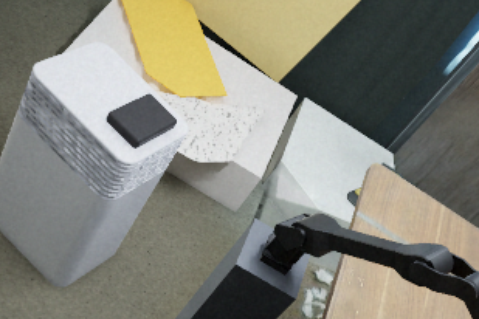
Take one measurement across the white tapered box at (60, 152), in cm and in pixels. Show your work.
Physical size ≈ 41.6 cm
Edge pixels: (12, 123), (144, 204)
Apparent size = sqrt((144 - 12)^2 + (204 - 123)^2) = 155 px
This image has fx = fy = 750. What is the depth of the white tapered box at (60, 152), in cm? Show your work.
Distance = focal length * physical size / apparent size = 750 * 41.6 / 155 = 201.3 cm
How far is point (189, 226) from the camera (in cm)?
264.6
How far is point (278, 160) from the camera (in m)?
2.90
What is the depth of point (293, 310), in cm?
266.8
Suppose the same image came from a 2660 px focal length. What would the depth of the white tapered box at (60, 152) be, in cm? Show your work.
Distance = focal length * physical size / apparent size = 2660 * 41.6 / 155 = 713.9 cm
